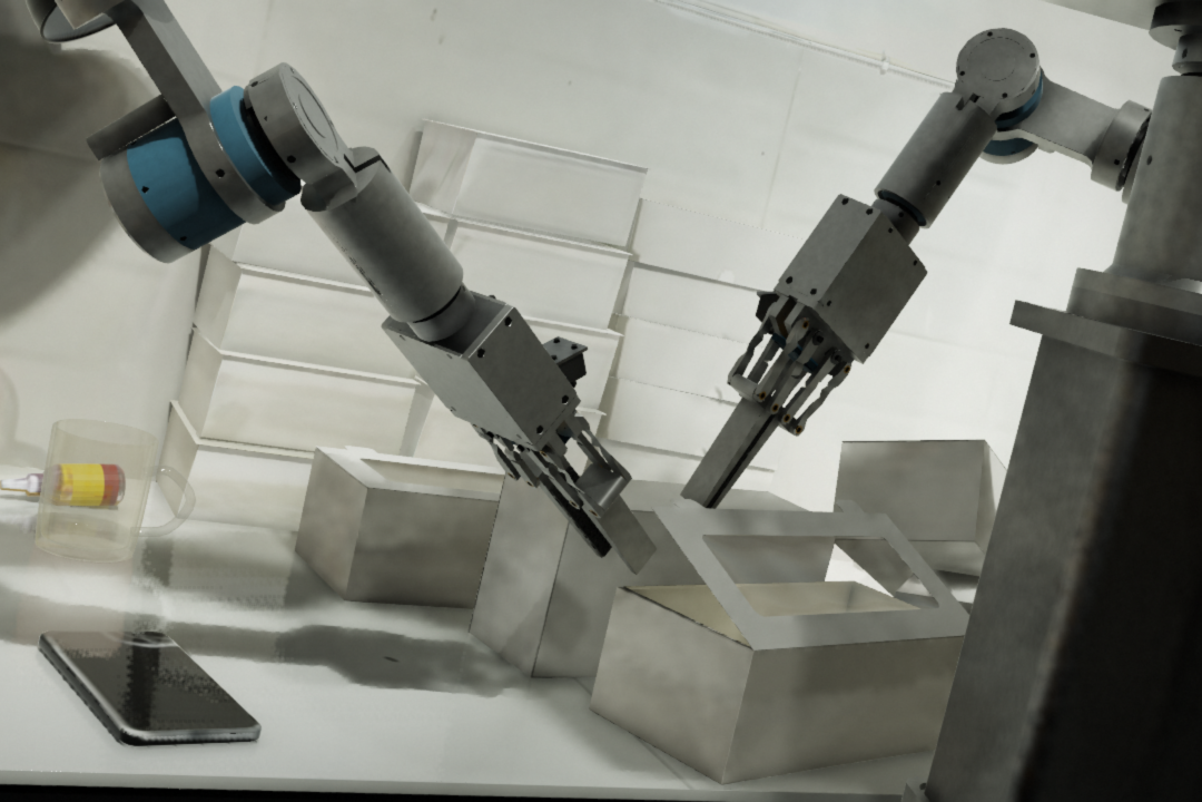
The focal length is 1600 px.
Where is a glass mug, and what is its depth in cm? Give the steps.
Pixel: (107, 489)
Endpoints: (42, 482), (193, 507)
Apparent span = √((193 - 42)² + (507 - 482)²) = 153 px
Real span ≈ 10.3 cm
Distance = focal length × real span / apparent span = 1600 × 10.3 / 153 = 107.7 cm
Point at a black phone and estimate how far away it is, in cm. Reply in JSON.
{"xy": [158, 697], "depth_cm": 86.6}
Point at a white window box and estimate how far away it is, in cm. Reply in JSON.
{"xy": [843, 655], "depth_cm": 101.6}
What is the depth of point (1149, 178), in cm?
80.5
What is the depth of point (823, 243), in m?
1.073
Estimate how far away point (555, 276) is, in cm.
135.2
